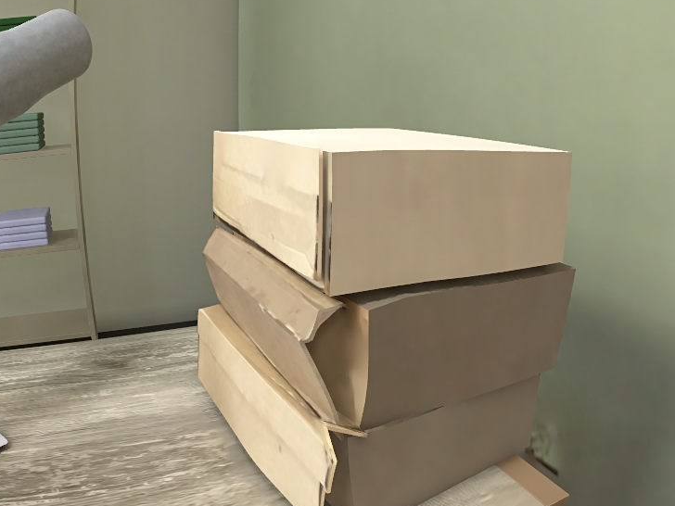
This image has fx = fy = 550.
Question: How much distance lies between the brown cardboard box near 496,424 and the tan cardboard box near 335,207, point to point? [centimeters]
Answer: Roughly 28.9cm in a straight line.

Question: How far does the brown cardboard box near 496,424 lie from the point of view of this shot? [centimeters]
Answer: Depth: 50.1cm.

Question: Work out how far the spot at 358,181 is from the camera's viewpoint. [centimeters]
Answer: The camera is 36.5cm from the spot at 358,181.

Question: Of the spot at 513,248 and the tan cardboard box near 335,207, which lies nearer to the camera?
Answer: The tan cardboard box near 335,207 is closer to the camera.

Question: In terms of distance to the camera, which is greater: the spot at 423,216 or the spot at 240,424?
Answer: It would be the spot at 240,424.

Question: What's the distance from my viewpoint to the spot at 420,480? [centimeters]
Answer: Roughly 45.6cm from the viewpoint.

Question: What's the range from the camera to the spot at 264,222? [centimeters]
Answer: Close to 47.0cm.

